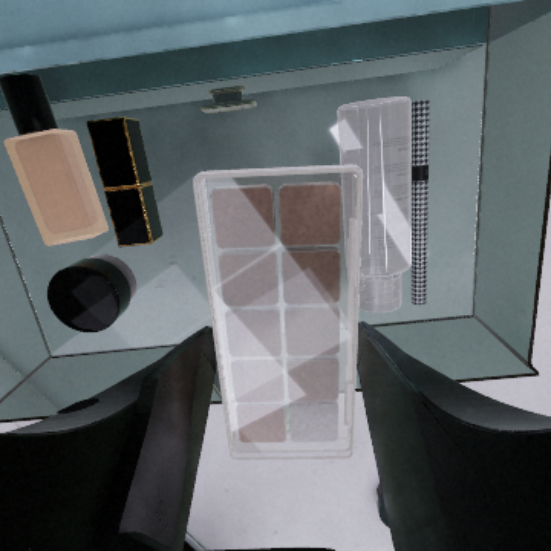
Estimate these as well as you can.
[request] Hey, how wide's the clear eyeshadow palette located at (283, 339)?
[reply] 54 mm
[request] How far is the clear eyeshadow palette located at (283, 339) away from the tan foundation bottle located at (61, 201)?
[reply] 170 mm
